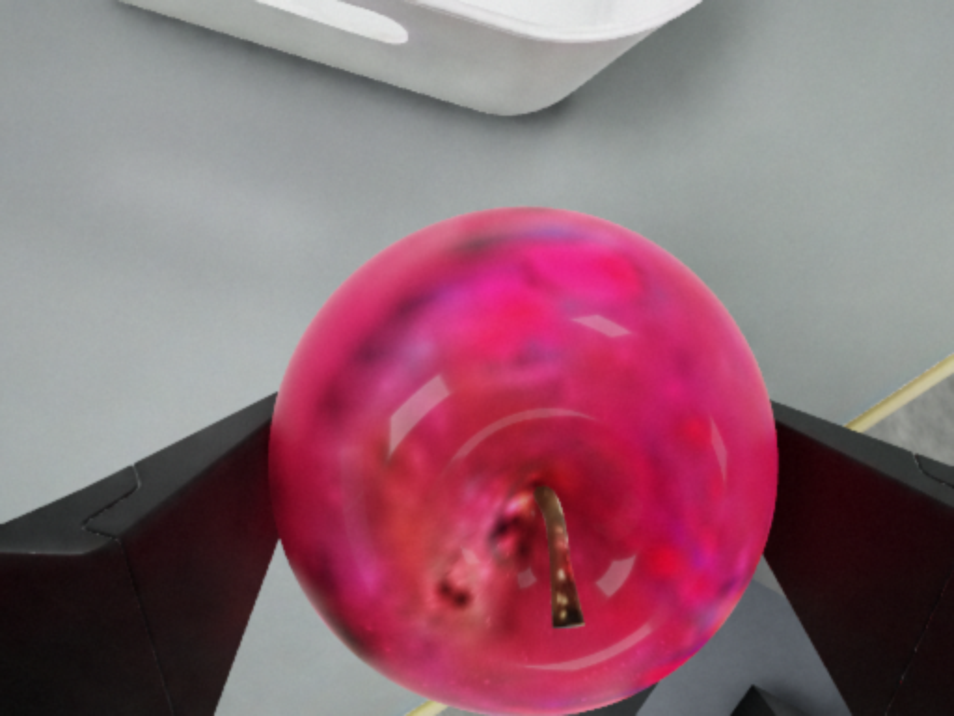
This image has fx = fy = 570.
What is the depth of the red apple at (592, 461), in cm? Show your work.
Real span ≈ 6.8 cm
Endpoints: (268, 461), (776, 461)
Apparent span = 776 - 268 = 508 px
Depth = focal length × real span / apparent span = 570 × 6.8 / 508 = 7.6 cm
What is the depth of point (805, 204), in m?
0.212
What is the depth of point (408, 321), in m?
0.070
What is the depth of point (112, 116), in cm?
18.8
